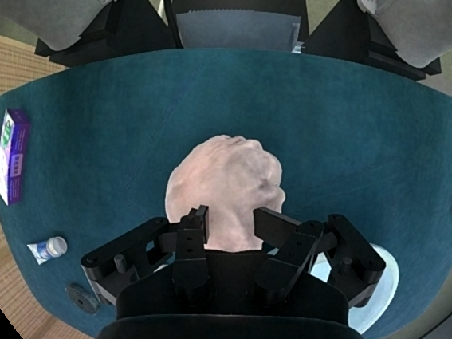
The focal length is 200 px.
Query: Find the gripper displacement, left-right and up-down in the camera view, that aligns it with the round disc.
A) 13 inches right / 11 inches down
B) 13 inches left / 11 inches up
C) 13 inches right / 11 inches up
D) 13 inches left / 11 inches down
Result: D
Query: Looking down the gripper's axis, how far ahead of the tips is the round disc?
A) 1 inch
B) 3 inches
C) 2 inches
Result: C
